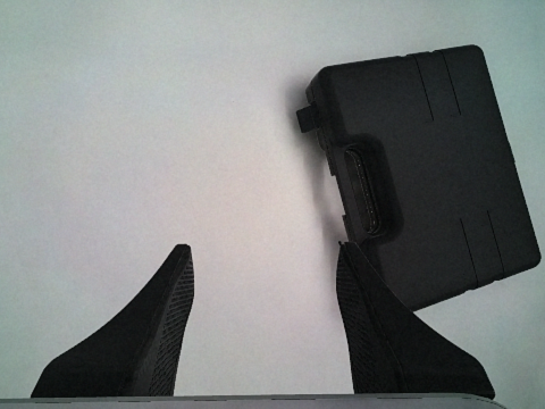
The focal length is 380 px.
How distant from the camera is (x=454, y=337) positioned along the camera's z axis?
0.46 m

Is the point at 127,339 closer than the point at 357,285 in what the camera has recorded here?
Yes

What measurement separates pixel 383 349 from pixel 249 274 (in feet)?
1.02

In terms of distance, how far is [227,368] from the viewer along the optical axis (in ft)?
1.27

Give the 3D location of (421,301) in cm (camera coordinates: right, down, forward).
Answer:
(15.1, 9.9, 38.6)

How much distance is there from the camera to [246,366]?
1.288 feet

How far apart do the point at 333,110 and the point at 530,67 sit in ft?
1.14

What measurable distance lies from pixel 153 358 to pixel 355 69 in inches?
14.26

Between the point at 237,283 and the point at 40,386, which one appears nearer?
the point at 40,386

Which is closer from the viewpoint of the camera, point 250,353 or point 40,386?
point 40,386

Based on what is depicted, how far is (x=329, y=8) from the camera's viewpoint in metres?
0.46

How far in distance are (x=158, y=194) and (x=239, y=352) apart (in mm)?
182

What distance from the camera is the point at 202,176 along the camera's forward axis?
0.40 m

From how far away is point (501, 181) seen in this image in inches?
16.79

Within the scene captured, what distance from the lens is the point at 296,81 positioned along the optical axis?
17.32 inches

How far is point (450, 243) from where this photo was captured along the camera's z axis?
0.40 m

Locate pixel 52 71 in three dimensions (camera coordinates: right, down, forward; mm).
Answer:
(-217, -132, 375)
